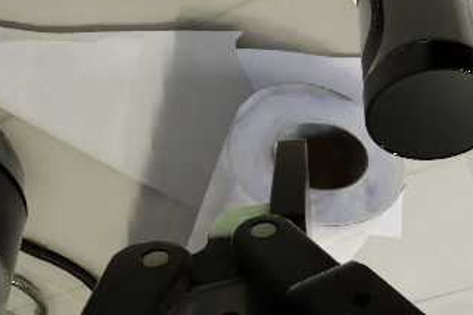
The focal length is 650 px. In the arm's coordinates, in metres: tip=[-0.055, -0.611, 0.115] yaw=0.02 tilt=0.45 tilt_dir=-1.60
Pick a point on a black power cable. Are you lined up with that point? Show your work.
Black power cable: pixel (64, 262)
Going straight down, the gripper lands at: (425, 70)
Error right in the image ≈ -0.210 m
Error up in the image ≈ -0.248 m
Image right, in the arm's axes = (cos(yaw), sin(yaw)) = (cos(0.02), sin(0.02)) = (1.000, 0.020)
Image up, in the arm's axes = (-sin(yaw), cos(yaw)) = (-0.020, 1.000)
Move = error right * image right + error up * image up = -0.210 * (1.000, 0.020) + (-0.248) * (-0.020, 1.000) = (-0.205, -0.252) m
Target = tip + move = (-0.055, -0.611) + (-0.205, -0.252) = (-0.260, -0.863) m
Distance to move = sqrt((-0.205)^2 + (-0.252)^2) = 0.325 m
Lined up (within 0.02 m)? 0.325 >= 0.02, so no
